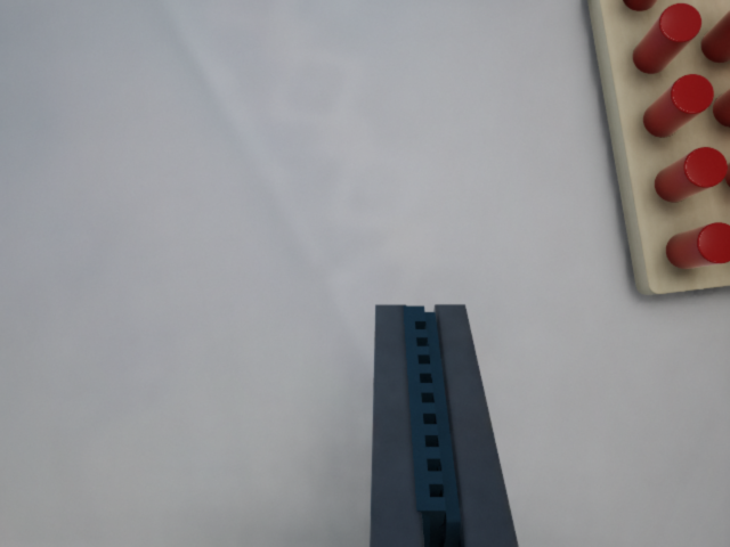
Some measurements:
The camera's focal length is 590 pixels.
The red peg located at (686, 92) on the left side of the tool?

No.

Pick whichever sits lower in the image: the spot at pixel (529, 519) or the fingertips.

The spot at pixel (529, 519).

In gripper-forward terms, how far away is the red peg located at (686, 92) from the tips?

0.12 m.

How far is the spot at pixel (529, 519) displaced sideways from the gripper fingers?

0.06 m to the right.

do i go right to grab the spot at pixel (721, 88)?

Yes.

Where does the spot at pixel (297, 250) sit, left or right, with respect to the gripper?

Left.

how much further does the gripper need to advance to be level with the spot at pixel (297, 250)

0.13 m.

